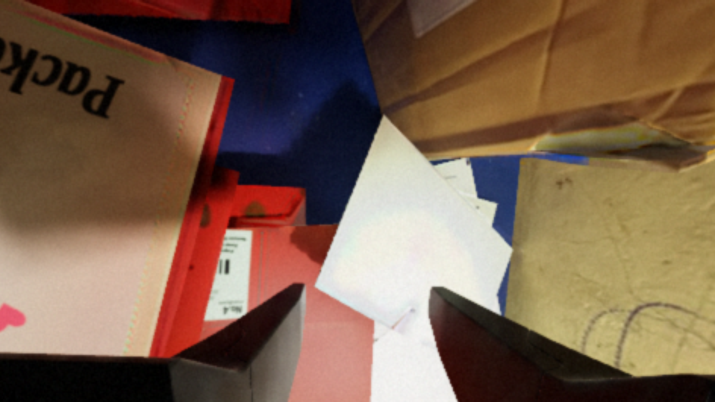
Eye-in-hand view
How deep is the white card at (387, 225) relative to the fingertips, in the gripper's pointing direction?
=> The remaining forward travel before the fingers are even with the white card at (387, 225) is 7.6 cm.
To center the white card at (387, 225) on the gripper's axis, what sideways and vertical motion is required?
=> Aiming the tool tip at the white card at (387, 225) without moving forward requires 1.8 cm right and 0.4 cm up.
Quick one: lateral offset from the jaws to the point at (346, 219)?
=> The lateral shift required before the jaws line up with the point at (346, 219) is 0.6 cm left.
How far forward, along the gripper's axis, is the point at (456, 150) from the tips of the jaws?
=> The remaining forward travel before the fingers are even with the point at (456, 150) is 9.8 cm.
How far does the hand need to go straight ahead to be even with the point at (346, 219)?
=> Projected onto the approach axis, the distance from the fingertips to the point at (346, 219) comes to 5.9 cm.
Under 9 cm from my fingertips to the point at (87, 328)? Yes or no?
=> no
Relative to my gripper, is the point at (456, 150) on the left or the right?
=> The point at (456, 150) lies to the gripper's right.
